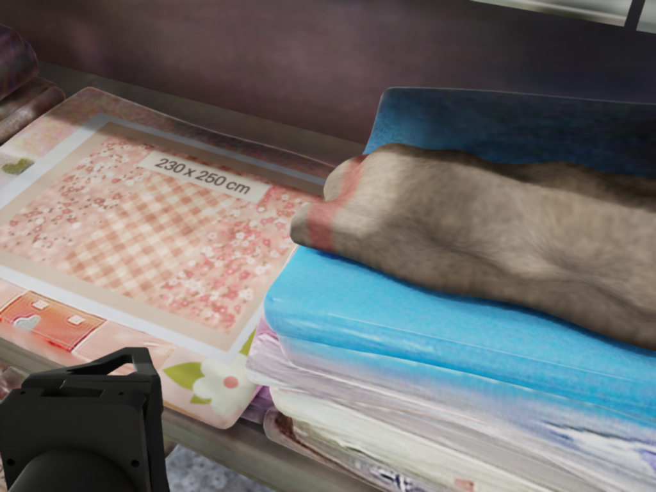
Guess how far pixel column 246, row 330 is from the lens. approx. 46.4 centimeters
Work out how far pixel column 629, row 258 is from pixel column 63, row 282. approx. 40.5 centimeters
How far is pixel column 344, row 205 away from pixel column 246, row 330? approx. 15.1 centimeters
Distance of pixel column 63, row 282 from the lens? approx. 50.9 centimeters
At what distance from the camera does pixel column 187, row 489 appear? approx. 56.8 centimeters
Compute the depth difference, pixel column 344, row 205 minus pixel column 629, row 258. approx. 6.1 centimeters
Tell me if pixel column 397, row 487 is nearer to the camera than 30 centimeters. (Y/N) N
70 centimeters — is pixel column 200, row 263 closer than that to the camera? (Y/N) Y
